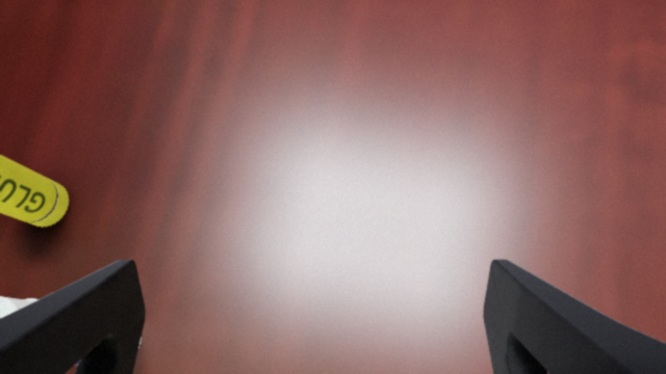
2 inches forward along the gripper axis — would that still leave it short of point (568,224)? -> Yes.
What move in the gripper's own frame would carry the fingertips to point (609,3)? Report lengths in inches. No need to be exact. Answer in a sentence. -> That's 6 inches to the right, 0 inches up and 8 inches forward.
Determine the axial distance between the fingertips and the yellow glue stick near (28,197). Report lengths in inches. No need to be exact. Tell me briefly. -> 6 inches more.
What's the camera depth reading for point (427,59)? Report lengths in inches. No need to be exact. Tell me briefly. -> 12 inches, roughly.
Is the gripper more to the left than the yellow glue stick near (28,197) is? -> No.
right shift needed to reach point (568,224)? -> Yes.
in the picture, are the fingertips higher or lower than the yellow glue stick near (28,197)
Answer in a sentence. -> In the picture, the fingertips appear lower than the yellow glue stick near (28,197).
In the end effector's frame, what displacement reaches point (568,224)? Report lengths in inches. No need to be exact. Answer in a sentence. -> It's 4 inches to the right, 3 inches down and 5 inches forward in the gripper's frame.
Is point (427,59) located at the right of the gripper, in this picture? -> Yes.
